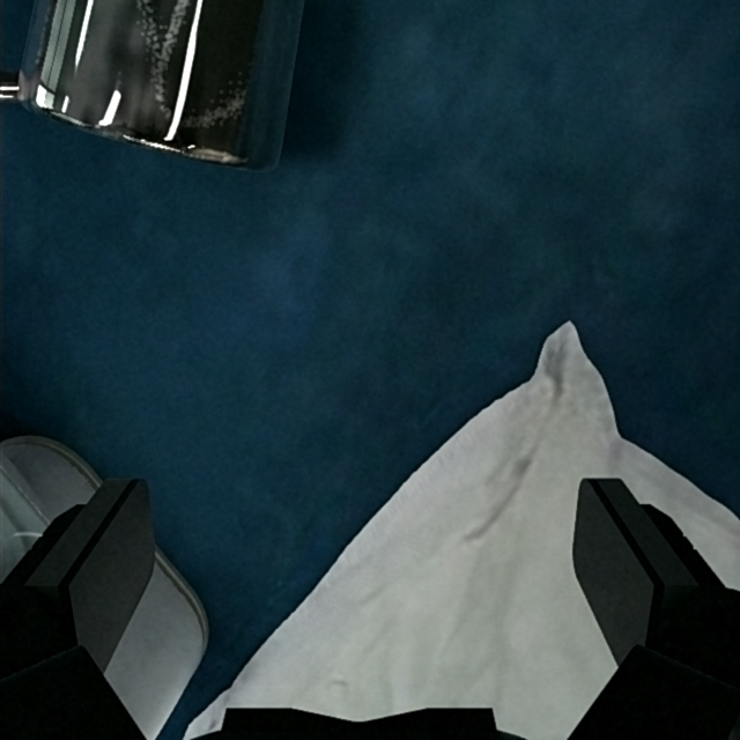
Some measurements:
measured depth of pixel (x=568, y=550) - 10.3 inches
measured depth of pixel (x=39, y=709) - 2.8 inches
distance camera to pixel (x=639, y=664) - 3.1 inches
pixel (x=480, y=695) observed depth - 11.5 inches
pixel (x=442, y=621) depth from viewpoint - 11.0 inches
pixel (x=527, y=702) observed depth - 11.4 inches
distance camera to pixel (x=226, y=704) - 12.2 inches
